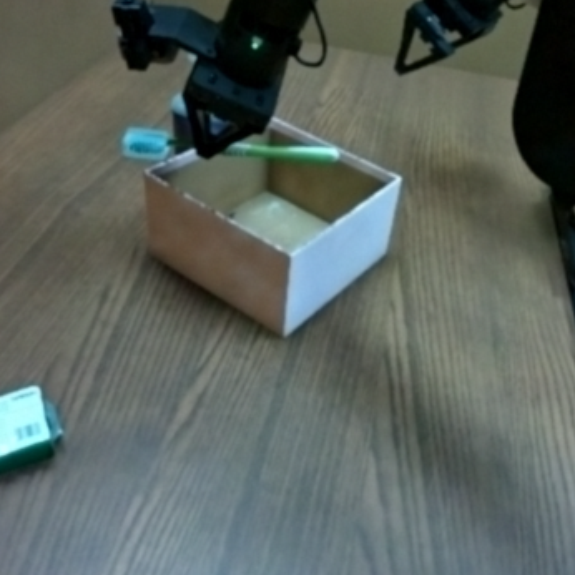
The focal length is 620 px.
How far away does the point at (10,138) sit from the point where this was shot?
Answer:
33.0 inches
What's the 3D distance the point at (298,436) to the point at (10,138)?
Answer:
22.6 inches
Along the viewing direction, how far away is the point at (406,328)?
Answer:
24.4 inches
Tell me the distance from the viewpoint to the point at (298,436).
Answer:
20.5 inches
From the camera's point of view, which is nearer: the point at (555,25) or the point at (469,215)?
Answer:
the point at (555,25)
